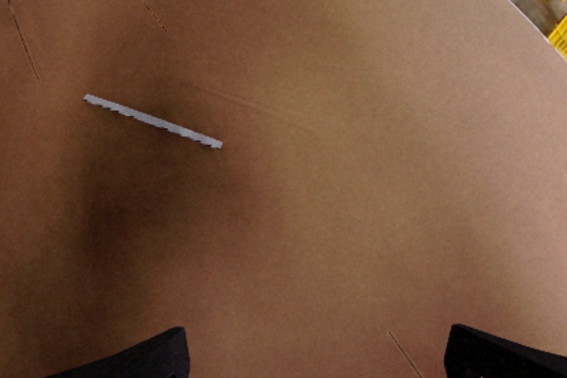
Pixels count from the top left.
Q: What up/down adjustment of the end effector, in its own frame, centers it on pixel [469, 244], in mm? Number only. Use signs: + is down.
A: 50
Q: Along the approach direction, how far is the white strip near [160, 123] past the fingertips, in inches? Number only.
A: 8.1
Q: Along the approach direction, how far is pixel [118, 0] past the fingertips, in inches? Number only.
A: 11.8
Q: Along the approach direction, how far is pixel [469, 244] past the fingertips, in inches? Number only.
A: 7.9
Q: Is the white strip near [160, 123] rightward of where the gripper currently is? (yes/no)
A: no
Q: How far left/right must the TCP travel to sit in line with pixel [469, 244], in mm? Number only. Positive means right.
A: 141
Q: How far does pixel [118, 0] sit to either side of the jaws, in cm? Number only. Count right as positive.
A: -18.0
